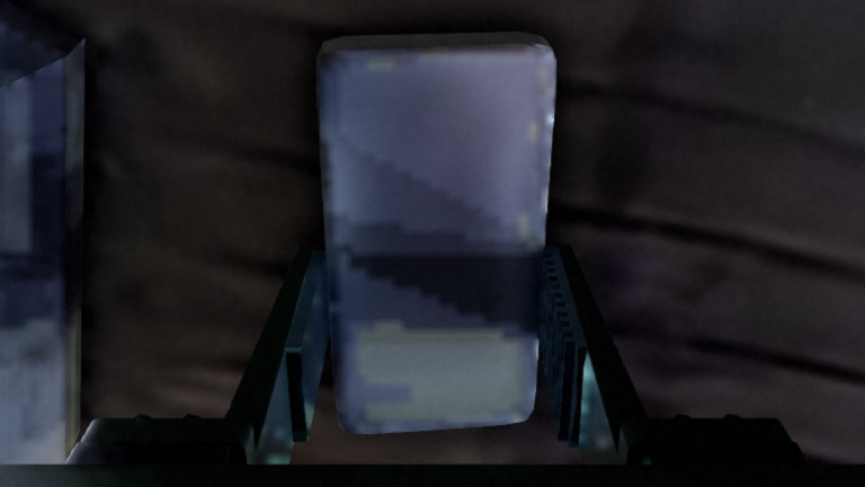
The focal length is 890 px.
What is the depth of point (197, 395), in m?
0.25
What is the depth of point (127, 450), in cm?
13.4
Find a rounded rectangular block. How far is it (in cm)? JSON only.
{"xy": [430, 138], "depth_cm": 19.5}
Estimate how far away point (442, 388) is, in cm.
22.5
